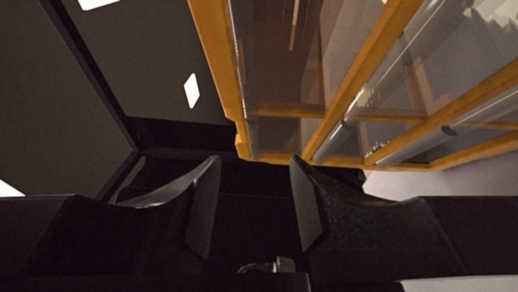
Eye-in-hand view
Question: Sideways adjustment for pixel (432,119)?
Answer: Right 16.1 centimetres

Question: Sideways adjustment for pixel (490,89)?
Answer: Right 16.0 centimetres

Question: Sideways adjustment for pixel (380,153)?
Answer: Right 16.2 centimetres

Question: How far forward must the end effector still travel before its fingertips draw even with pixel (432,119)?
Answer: 4.0 centimetres

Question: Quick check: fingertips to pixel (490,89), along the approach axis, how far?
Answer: 2.5 centimetres

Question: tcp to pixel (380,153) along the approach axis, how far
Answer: 5.9 centimetres

